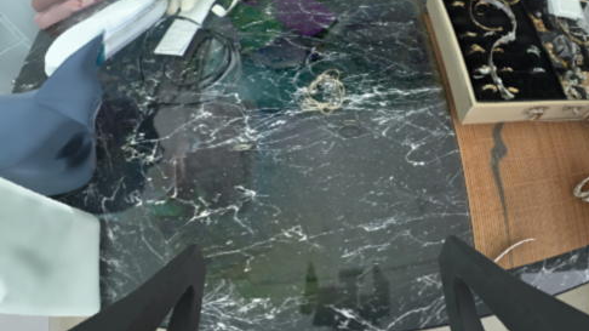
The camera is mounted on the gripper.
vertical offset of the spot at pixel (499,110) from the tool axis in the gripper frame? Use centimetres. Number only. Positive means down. 1.7
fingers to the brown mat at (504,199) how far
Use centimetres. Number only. 24.3
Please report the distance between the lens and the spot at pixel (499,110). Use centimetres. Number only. 26.7
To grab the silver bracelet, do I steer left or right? right
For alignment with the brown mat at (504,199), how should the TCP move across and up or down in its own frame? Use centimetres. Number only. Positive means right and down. 18.5, 9.1
